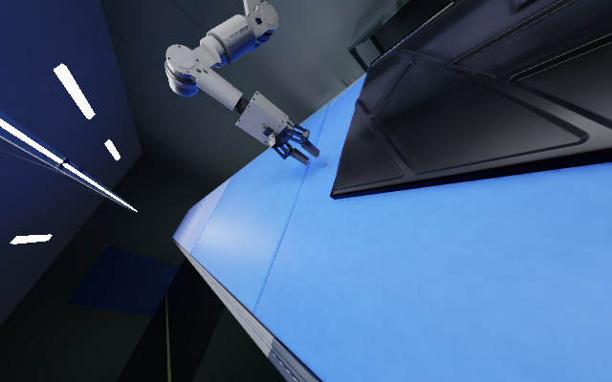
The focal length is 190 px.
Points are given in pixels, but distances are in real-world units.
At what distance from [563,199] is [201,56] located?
0.632 m

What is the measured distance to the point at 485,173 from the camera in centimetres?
23.3

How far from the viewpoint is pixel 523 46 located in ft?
0.817

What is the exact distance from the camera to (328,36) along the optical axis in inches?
70.60

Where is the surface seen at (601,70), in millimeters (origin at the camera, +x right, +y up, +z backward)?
(287, 118, -184)

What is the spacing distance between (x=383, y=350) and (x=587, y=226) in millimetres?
236

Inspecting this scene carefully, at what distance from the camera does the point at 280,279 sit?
47.3 centimetres

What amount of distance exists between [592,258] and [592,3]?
28.5cm

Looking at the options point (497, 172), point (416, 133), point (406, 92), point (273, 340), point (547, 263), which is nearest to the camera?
point (547, 263)

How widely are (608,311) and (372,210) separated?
0.244 meters

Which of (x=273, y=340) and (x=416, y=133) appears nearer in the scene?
(x=416, y=133)

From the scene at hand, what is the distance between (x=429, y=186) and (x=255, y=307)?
49.9 cm

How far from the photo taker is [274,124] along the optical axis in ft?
1.489

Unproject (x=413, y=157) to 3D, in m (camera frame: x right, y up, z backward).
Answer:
(0.178, 0.056, -0.314)

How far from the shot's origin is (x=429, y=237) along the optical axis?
0.852ft

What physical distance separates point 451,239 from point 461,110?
0.187 metres

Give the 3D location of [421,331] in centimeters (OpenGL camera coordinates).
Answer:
(13.3, -16.2, -21.8)

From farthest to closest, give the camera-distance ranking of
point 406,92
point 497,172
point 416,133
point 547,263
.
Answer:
point 406,92 > point 416,133 > point 497,172 > point 547,263

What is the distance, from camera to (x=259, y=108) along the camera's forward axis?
0.425 meters

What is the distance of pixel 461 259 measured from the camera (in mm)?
222

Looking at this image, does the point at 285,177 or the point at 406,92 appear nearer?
the point at 406,92

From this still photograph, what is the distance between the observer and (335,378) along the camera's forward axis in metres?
0.264

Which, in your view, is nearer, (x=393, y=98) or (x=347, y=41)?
(x=393, y=98)
